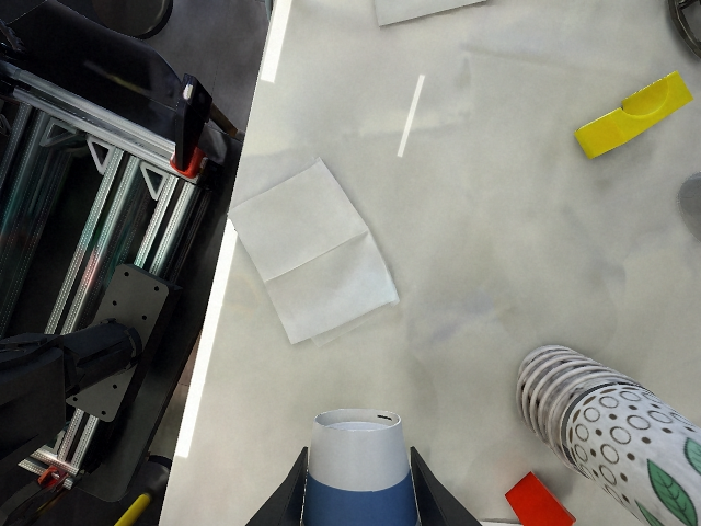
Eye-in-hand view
farther object (the red block seen at (x=527, y=502) | the spot at pixel (x=113, y=107))	The spot at pixel (x=113, y=107)
true distance the yellow block seen at (x=668, y=95) to the red block seen at (x=527, y=502)	39.3cm
distance the spot at pixel (x=325, y=192) to the folded paper seen at (x=296, y=255)	7.0cm
the spot at pixel (x=254, y=72) distance to camera	104.3cm
depth to the spot at pixel (x=648, y=236)	22.8cm
the folded paper seen at (x=296, y=255) z-depth	23.2cm
the yellow block seen at (x=668, y=95) range from camera	18.7cm
greater camera distance (the spot at pixel (x=369, y=35), the spot at pixel (x=209, y=140))	The spot at pixel (x=209, y=140)
